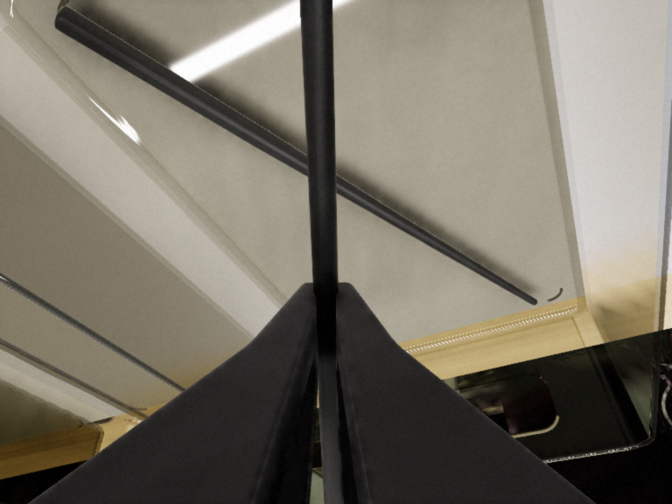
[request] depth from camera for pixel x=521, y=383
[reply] 54.6 in.
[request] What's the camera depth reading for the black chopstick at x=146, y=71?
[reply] 5.8 in.
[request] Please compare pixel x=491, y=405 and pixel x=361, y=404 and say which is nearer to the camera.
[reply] Pixel x=361, y=404.
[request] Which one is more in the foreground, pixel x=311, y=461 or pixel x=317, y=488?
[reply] Pixel x=311, y=461.
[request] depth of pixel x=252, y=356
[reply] 2.4 in.
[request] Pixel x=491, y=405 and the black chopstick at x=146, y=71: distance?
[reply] 74.9 in.
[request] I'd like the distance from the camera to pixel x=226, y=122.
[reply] 6.4 in.
